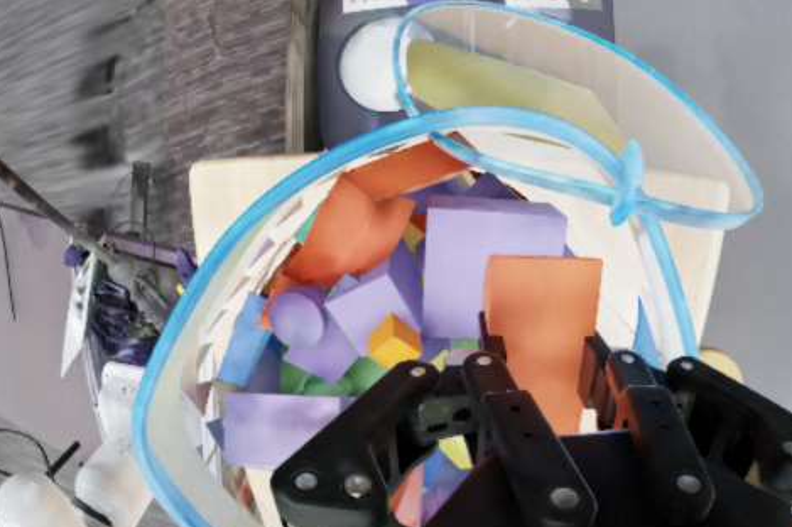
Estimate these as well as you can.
[request] Work out how far the gripper fingertips are from the purple block @ x=341, y=355. Use cm. Round it.
[reply] 12 cm in a straight line.
[request] how far to strafe and how far to raise or lower to aim at the orange-red block @ x=335, y=249
Use cm. Round it.
[reply] That's 9 cm left and 2 cm up.
[request] What offset, measured in the gripper's frame, separates the fingertips from the small orange cube? Use cm. Round it.
[reply] It needs 6 cm left, 2 cm down and 4 cm forward.
